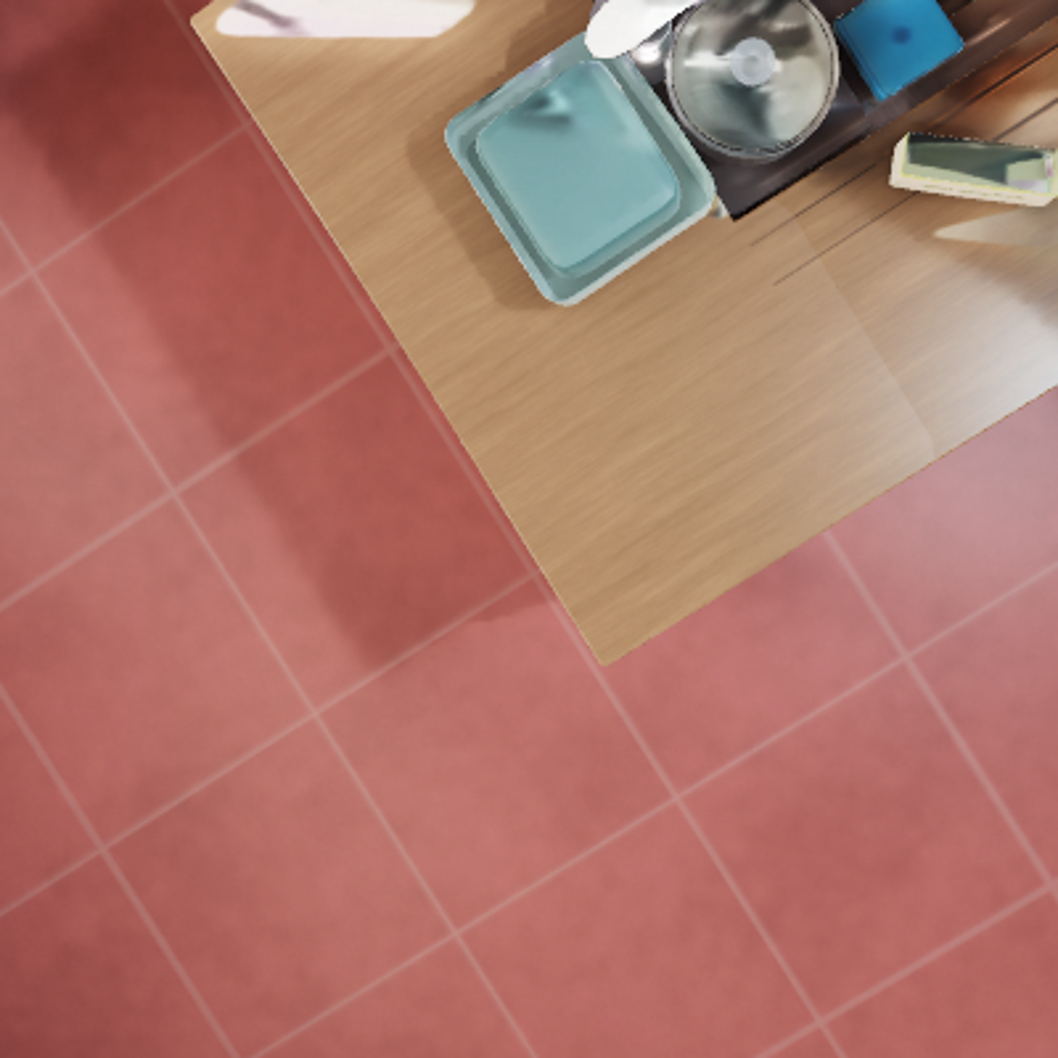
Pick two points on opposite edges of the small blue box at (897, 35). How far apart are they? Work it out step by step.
Actual size ≈ 9.9 cm
Edge pixels: (854, 62), (941, 8)
Apparent size = √((941 − 854)² + (62 − 8)²) = 102 px
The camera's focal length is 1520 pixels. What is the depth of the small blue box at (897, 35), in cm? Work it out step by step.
Distance from the camera = focal length × actual size / apparent size = 1520 × 9.9 / 102 = 147.5 cm
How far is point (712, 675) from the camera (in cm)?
226.6
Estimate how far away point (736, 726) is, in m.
2.267
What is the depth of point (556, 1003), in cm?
231.1
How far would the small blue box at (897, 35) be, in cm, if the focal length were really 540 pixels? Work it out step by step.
Distance from the camera = focal length × actual size / apparent size = 540 × 9.9 / 102 = 52.4 cm
